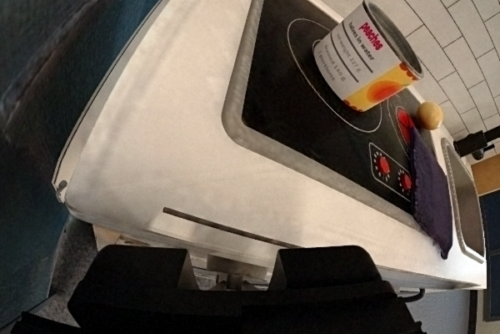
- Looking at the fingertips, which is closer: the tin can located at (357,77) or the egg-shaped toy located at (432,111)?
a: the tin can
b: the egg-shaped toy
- a
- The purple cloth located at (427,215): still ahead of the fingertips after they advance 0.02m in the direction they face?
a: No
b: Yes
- b
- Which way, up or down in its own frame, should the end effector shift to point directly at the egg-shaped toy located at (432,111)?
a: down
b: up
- b
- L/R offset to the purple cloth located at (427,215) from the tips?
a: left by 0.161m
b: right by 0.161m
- b
